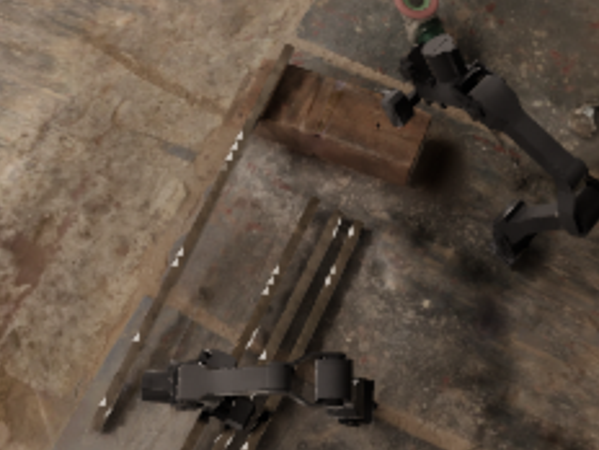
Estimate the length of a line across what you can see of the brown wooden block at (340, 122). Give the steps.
True size ≈ 33.5 cm
Endpoints: (271, 98), (420, 150)
Size in the image = √((420 - 271)² + (150 - 98)²) = 158 px
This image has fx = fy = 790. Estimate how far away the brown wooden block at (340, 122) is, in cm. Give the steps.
Distance from the camera = focal length · true size / size in the image = 790 · 33.5 / 158 = 167.5 cm
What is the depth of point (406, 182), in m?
1.632
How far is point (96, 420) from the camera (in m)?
1.545
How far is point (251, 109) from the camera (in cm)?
165.5
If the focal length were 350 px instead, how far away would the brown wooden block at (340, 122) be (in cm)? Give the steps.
Distance from the camera = focal length · true size / size in the image = 350 · 33.5 / 158 = 74.2 cm
